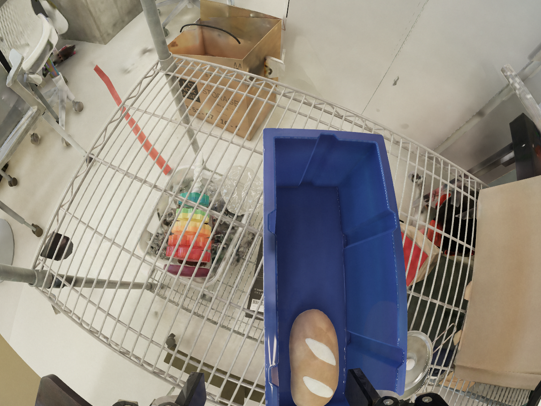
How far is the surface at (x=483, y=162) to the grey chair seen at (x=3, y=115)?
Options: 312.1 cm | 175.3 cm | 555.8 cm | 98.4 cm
175.3 cm
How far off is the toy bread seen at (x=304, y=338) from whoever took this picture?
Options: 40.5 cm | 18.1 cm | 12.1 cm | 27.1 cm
27.1 cm
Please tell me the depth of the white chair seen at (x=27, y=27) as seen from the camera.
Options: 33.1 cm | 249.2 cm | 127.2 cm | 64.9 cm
64.9 cm
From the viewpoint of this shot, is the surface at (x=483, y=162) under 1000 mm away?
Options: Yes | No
Yes
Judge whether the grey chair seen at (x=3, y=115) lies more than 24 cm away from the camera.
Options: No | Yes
Yes
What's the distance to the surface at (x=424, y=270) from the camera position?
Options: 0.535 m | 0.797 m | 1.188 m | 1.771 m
0.535 m
